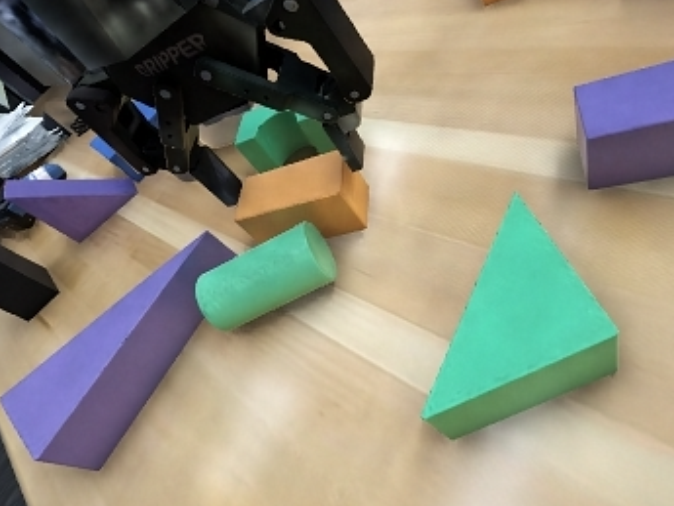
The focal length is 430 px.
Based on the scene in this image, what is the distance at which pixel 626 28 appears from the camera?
0.25 m

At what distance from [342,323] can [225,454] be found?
0.295 feet

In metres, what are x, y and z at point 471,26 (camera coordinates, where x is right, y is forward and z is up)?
(0.108, 0.329, 0.182)

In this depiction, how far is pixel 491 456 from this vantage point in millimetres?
175

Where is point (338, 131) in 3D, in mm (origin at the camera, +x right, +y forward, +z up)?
(1, 218, 63)

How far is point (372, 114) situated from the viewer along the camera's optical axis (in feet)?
1.08

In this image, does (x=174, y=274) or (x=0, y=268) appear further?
(x=0, y=268)

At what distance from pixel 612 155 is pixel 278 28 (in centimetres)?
15.8

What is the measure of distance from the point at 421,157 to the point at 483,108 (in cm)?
5.3

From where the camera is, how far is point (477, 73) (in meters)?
0.30

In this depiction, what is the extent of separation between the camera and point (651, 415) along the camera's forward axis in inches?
6.16

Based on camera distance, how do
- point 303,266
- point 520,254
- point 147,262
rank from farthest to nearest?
point 147,262, point 303,266, point 520,254

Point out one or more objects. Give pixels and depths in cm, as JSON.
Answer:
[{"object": "purple triangle block", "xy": [92, 391], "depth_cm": 25.3}, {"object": "green triangle block", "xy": [528, 354], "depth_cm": 15.1}, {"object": "purple wedge block", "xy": [83, 202], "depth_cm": 41.7}]

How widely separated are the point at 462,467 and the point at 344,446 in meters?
0.05

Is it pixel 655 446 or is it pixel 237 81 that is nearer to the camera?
pixel 655 446

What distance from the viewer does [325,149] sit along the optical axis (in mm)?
322

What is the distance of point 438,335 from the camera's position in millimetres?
211

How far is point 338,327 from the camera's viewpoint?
0.24 metres
